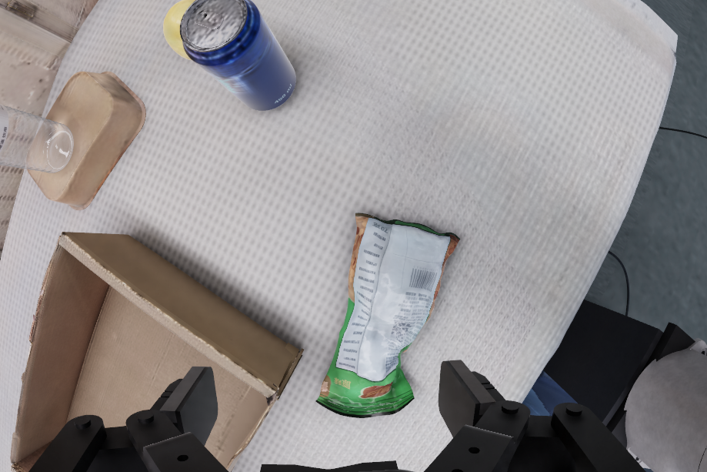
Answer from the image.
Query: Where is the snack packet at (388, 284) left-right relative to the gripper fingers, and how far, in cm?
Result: Should be 5.7 cm right.
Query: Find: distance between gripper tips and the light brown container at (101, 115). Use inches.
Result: The light brown container at (101, 115) is 16.1 in away.
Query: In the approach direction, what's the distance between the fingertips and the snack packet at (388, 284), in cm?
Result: Around 21.7 cm to go.
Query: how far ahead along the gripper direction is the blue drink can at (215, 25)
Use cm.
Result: Approximately 13.8 cm.
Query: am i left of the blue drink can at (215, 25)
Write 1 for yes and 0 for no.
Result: 0
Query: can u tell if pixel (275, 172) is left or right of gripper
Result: From what I can see, left.
